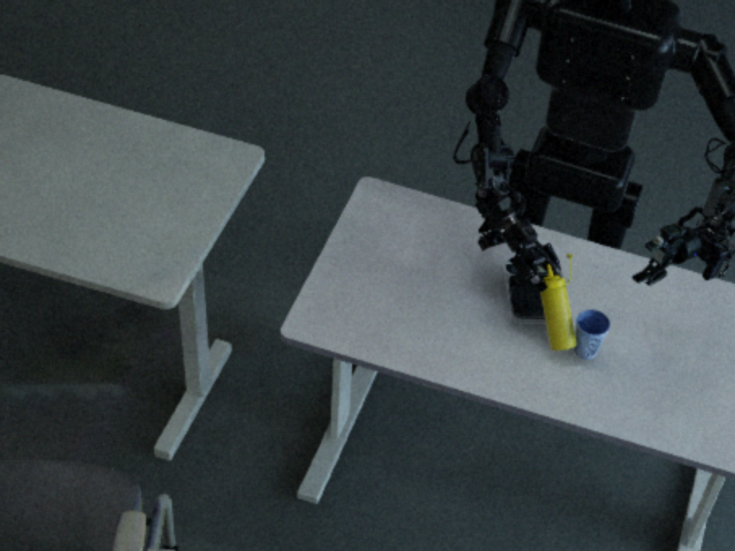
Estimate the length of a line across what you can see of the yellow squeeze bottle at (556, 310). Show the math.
Real span ≈ 14.6 cm
Endpoints: (553, 289), (564, 349)
Span in the image = √((564 - 553)² + (349 - 289)²) = 61 px
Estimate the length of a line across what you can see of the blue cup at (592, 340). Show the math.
Real span ≈ 11.6 cm
Endpoints: (592, 309), (592, 358)
Span in the image = 358 - 309 = 49 px
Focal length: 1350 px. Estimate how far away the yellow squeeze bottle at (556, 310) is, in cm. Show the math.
Distance = focal length · real span / span in the image = 1350 · 14.6 / 61 = 323.1 cm
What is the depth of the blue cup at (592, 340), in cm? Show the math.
Distance = focal length · real span / span in the image = 1350 · 11.6 / 49 = 319.6 cm
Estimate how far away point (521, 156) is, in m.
3.648
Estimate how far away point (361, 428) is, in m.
3.975
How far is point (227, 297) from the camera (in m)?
4.219
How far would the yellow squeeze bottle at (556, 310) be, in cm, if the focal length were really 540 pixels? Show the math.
Distance = focal length · real span / span in the image = 540 · 14.6 / 61 = 129.2 cm
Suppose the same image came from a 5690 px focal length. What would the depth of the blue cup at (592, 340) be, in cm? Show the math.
Distance = focal length · real span / span in the image = 5690 · 11.6 / 49 = 1347.0 cm
